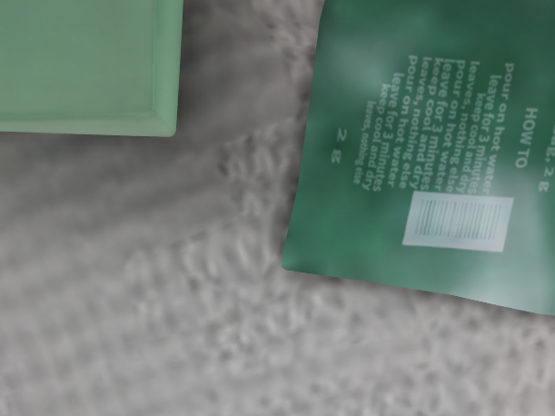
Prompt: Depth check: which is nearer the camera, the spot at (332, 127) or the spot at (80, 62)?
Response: the spot at (80, 62)

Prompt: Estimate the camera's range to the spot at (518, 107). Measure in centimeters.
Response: 22.0 cm

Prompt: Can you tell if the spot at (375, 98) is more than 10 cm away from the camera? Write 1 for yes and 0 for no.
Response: 1

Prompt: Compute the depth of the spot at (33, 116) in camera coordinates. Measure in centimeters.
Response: 16.2 cm

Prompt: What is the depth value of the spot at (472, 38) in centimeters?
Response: 22.0 cm

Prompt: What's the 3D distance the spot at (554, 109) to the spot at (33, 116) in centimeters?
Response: 13.4 cm

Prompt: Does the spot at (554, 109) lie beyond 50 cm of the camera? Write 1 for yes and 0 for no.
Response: 0

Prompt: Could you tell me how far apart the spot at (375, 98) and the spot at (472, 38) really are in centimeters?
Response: 2.9 cm

